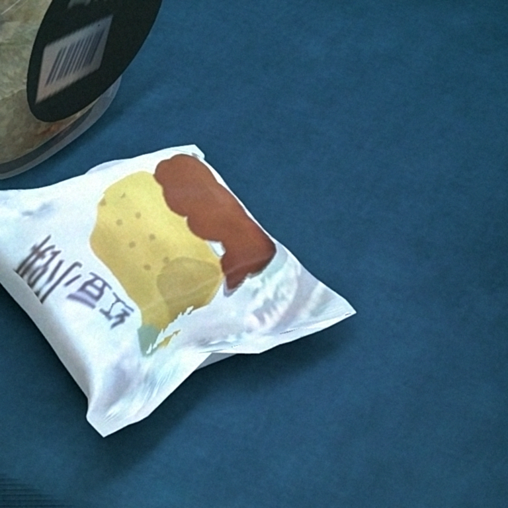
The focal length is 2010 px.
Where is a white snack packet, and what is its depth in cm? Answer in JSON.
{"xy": [197, 296], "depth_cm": 56.6}
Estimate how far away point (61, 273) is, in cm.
57.0
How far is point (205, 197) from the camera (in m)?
0.595
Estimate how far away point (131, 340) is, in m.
0.554
